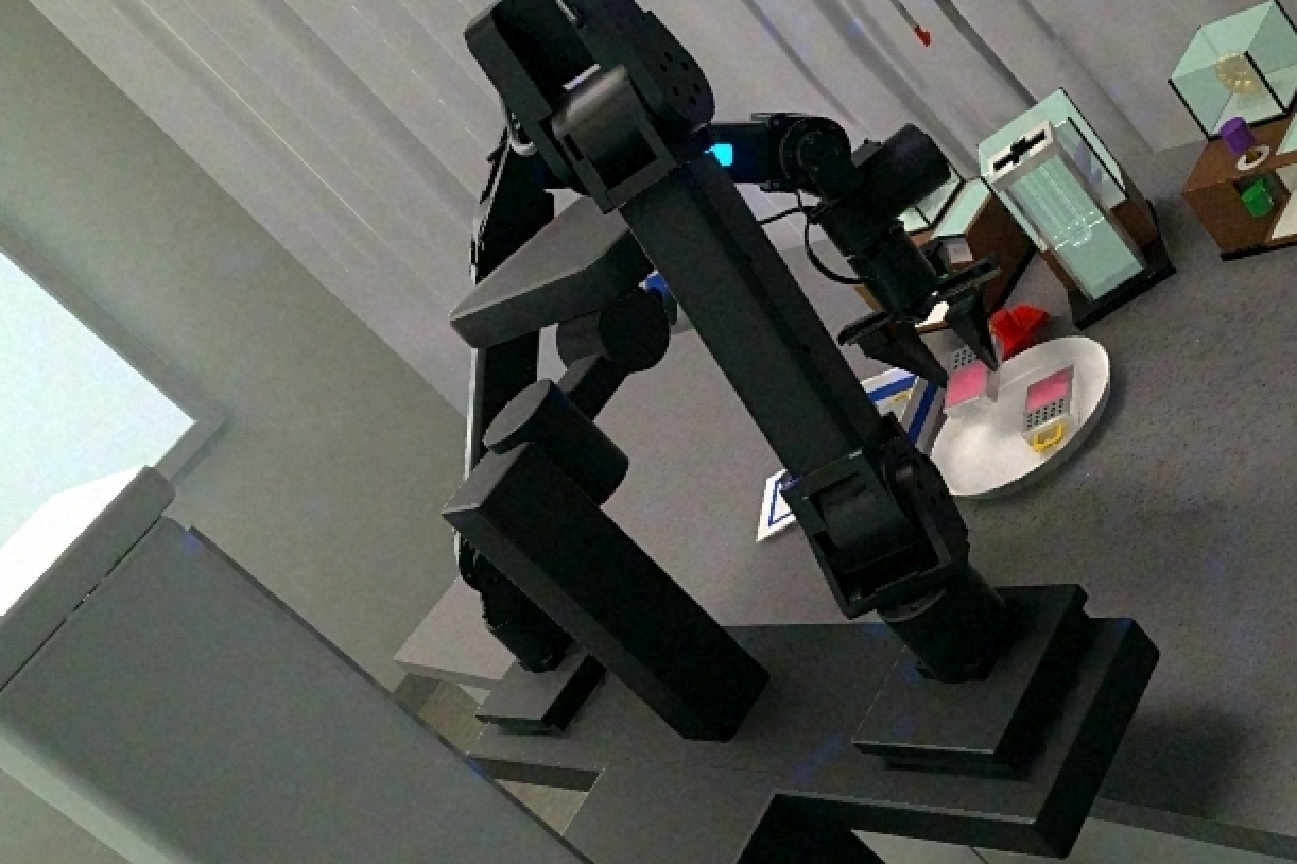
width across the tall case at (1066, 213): 0.12 m.
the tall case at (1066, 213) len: 0.21 m.
